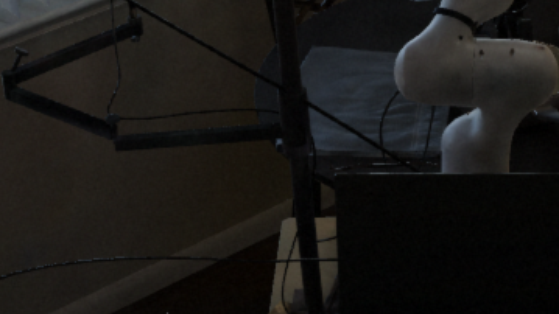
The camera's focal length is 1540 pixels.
Q1. The point at 291,157 — depth? No need to be exact.
A1. About 2.3 m.

Q2. The point at 467,251 — depth? No need to be exact.
A2. About 2.3 m.

Q3. The pan at 550,106 — depth? No need to be exact.
A3. About 3.1 m.

Q4. The point at 491,153 — depth? No need to be exact.
A4. About 2.5 m.

